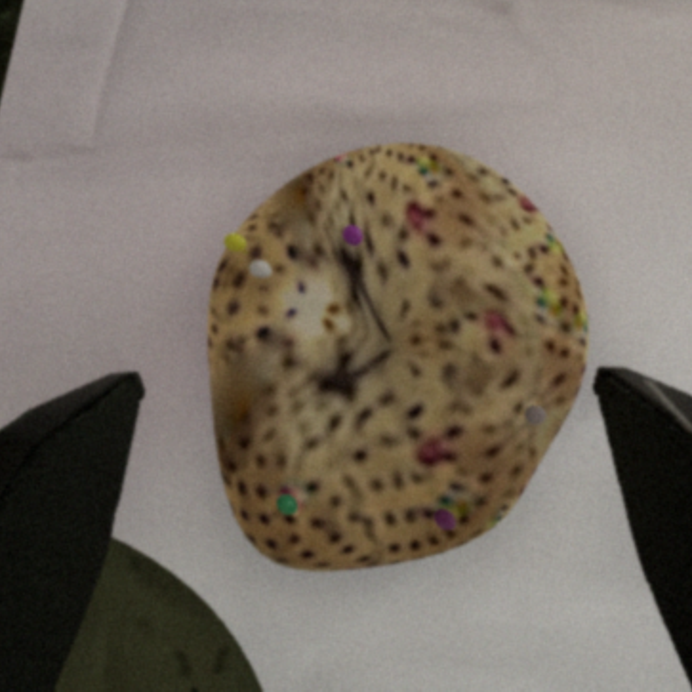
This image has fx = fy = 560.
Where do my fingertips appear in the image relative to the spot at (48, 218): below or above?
Below
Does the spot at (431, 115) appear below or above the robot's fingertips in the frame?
Above
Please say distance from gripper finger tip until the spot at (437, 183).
42 mm
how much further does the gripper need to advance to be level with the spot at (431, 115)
75 mm
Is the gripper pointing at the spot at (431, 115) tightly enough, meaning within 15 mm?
No
